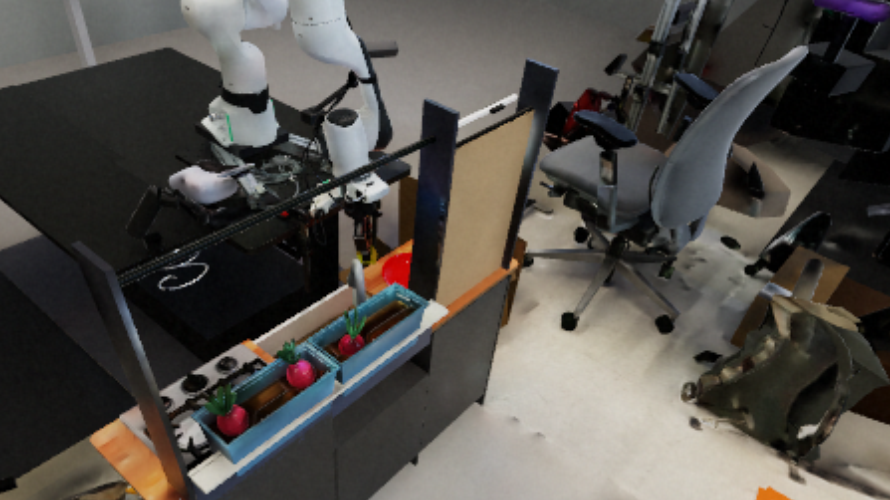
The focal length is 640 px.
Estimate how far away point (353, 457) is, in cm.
156.9
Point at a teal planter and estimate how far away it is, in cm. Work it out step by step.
Location: (267, 417)
Opposite edges: (253, 374), (286, 425)
Apparent span = √((286 − 253)² + (425 − 374)²) = 61 px
Physical span ≈ 11.4 cm
Depth = focal length × physical span / apparent span = 640 × 11.4 / 61 = 119.6 cm
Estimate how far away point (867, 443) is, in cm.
219.9
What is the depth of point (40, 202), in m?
1.58
